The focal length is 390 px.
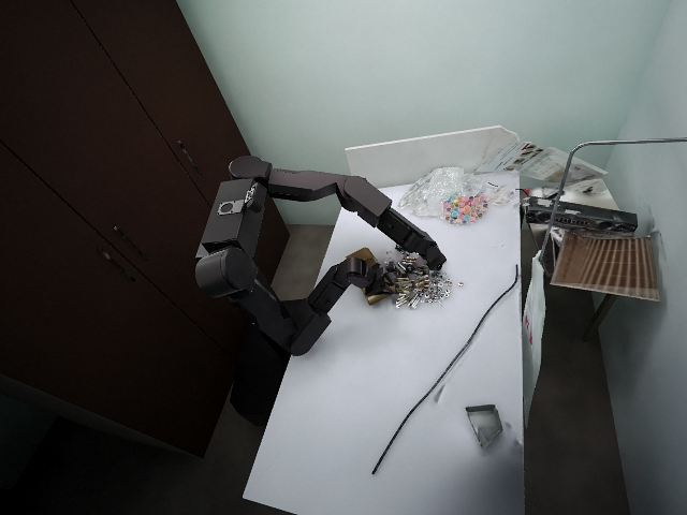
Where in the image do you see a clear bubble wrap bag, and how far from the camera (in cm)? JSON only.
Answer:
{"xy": [422, 197], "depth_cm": 167.1}

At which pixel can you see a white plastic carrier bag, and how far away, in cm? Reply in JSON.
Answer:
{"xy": [531, 332], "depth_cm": 120.1}

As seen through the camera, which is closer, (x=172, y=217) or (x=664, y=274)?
(x=664, y=274)

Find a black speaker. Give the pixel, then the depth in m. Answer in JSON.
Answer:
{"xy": [602, 222], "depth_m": 1.426}

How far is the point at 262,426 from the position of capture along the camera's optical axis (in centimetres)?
199.6

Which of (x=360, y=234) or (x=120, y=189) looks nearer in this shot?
(x=120, y=189)

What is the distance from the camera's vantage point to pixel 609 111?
1.71m

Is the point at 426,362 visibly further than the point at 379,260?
No

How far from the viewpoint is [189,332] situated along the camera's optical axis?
1.81 m

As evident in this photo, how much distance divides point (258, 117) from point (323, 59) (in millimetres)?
540

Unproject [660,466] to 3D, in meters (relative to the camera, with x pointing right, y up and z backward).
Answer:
(1.055, -0.695, -1.284)

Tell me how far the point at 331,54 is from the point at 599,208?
130.9 cm

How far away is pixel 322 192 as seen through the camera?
1323mm

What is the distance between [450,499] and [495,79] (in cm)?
163.6

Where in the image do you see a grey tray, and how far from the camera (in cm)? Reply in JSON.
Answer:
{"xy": [481, 422], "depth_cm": 110.6}

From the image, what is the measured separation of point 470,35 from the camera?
1593 millimetres

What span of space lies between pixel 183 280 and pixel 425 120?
1408 millimetres

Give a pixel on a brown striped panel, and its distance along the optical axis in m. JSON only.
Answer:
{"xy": [624, 268], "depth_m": 1.358}

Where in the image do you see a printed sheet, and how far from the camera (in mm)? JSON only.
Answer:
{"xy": [510, 157], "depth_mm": 1636}

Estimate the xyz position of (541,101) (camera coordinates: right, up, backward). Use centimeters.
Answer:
(89.5, 70.6, -174.4)

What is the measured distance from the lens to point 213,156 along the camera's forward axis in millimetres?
1918

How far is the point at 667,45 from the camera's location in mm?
1379

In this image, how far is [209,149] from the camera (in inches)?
74.49
